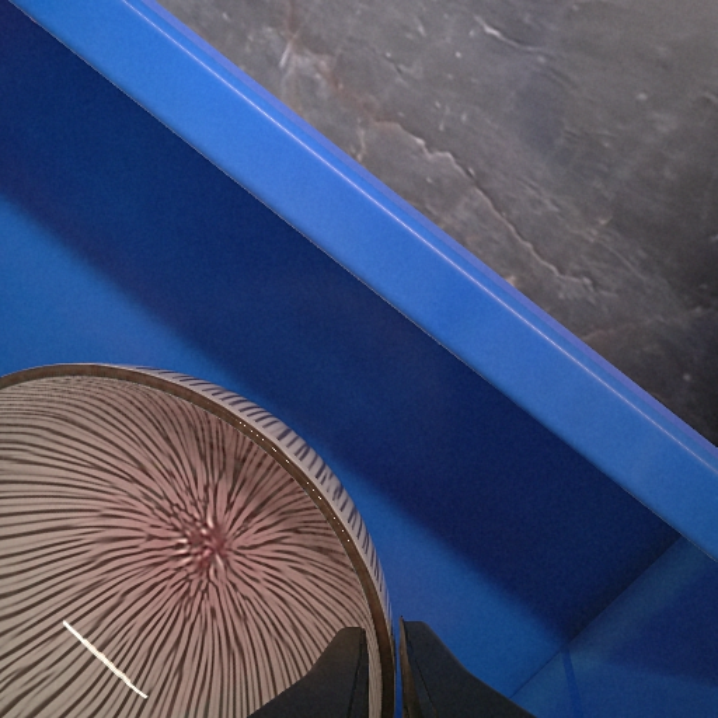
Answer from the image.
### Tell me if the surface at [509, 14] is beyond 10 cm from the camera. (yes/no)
yes

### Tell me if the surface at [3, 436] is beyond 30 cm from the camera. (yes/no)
no

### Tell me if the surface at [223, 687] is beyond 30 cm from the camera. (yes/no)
no

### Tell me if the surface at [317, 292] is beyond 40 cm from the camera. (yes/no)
no

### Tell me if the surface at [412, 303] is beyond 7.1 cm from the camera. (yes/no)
yes

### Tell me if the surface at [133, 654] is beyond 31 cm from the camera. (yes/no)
no

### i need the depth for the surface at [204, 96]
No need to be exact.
11 cm

